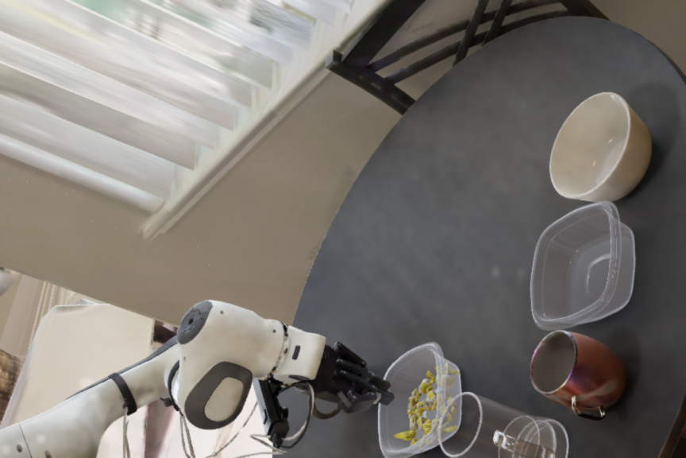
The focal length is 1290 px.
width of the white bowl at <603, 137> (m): 0.16
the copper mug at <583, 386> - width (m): 0.13
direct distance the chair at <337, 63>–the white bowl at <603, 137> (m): 0.71
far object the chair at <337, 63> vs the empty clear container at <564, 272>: chair
